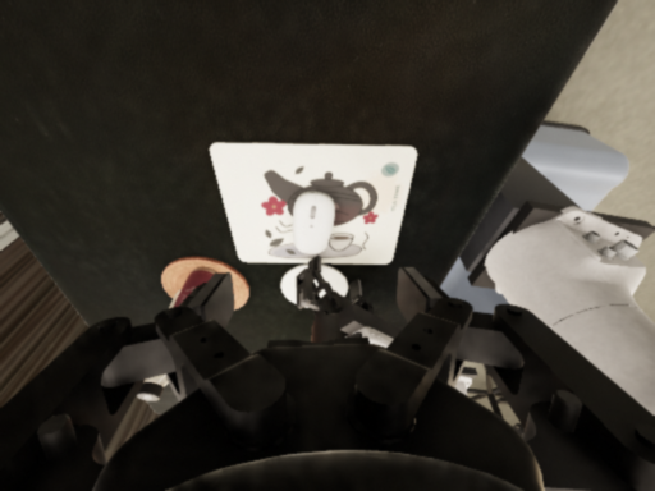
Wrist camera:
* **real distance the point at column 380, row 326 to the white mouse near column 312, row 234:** 15.5 cm
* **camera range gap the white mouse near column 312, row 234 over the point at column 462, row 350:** 30.6 cm
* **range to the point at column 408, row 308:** 13.3 cm
